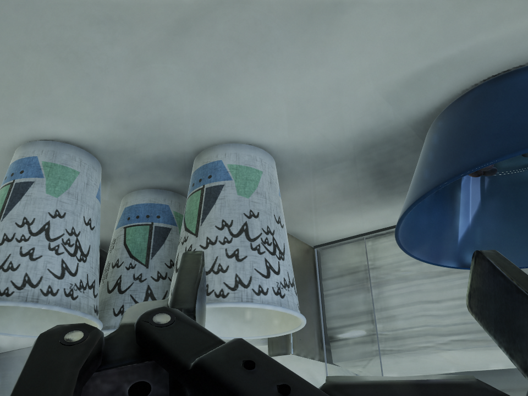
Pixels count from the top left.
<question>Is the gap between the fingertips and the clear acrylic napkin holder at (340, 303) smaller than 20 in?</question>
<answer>Yep</answer>
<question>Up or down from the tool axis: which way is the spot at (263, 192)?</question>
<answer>Down</answer>
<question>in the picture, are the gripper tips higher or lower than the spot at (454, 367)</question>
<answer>Higher</answer>
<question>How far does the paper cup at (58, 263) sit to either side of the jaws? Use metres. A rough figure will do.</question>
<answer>0.14 m to the left</answer>
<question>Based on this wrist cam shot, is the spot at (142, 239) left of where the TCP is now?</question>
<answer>Yep</answer>
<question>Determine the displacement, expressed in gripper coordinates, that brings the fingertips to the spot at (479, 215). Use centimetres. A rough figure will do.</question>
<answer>14 cm to the right, 5 cm down and 17 cm forward</answer>
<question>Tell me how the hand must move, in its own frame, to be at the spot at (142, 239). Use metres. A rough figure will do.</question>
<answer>0.10 m to the left, 0.07 m down and 0.18 m forward</answer>
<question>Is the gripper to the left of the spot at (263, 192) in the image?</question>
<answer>Nope</answer>
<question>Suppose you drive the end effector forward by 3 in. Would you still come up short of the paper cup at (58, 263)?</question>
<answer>Yep</answer>
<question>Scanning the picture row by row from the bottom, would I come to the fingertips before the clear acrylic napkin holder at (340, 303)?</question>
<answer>Nope</answer>
